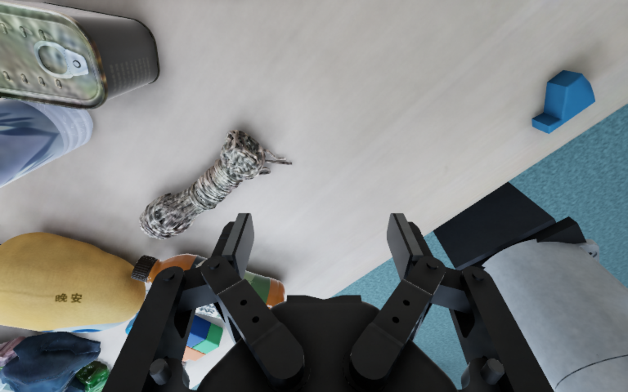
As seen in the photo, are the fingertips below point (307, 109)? Yes.
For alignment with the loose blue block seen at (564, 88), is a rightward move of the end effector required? Yes.
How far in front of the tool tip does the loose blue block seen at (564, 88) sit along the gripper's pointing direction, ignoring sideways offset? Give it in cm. 11.1
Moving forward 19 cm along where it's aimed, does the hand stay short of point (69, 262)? No.
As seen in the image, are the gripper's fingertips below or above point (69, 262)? Above.
